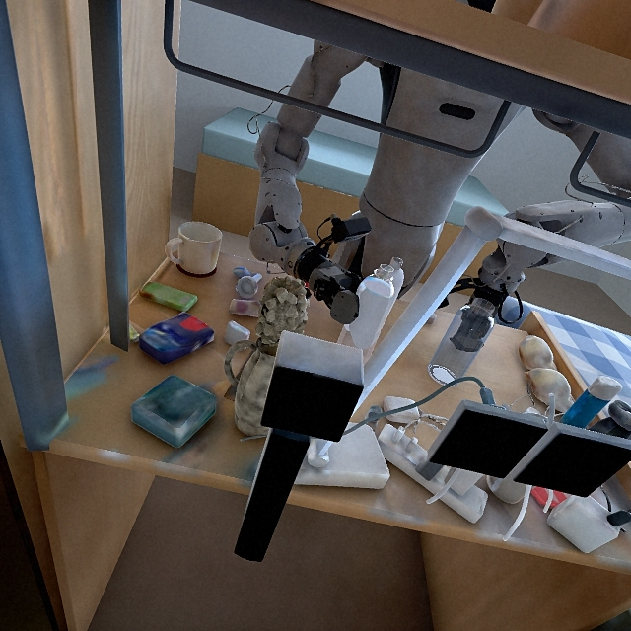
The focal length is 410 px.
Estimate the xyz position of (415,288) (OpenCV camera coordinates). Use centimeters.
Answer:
(67.8, -18.4, 279.6)

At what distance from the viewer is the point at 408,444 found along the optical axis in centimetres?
58.5

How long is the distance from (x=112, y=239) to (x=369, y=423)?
449mm

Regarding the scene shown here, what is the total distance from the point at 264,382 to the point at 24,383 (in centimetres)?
25.6

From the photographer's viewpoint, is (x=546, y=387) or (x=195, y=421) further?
(x=546, y=387)

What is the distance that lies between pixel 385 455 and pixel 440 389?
0.177m

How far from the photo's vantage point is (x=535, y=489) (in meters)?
0.622

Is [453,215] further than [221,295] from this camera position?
Yes

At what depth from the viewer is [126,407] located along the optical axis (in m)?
0.563

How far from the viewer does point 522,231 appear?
345 millimetres

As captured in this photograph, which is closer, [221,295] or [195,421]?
[195,421]

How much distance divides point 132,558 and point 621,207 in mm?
1381

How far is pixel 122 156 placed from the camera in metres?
0.472

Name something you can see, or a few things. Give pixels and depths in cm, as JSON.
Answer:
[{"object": "white desk lamp", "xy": [403, 330], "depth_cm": 41.0}, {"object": "dark teal box", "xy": [187, 409], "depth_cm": 54.7}, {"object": "clear bottle", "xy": [465, 325], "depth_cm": 71.3}, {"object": "white charger", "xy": [586, 517], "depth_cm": 54.6}]

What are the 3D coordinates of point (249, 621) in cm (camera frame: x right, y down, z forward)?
(-16.5, 76.9, 103.7)

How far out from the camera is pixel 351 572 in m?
1.196

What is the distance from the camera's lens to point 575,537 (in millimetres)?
562

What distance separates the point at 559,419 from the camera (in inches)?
31.03
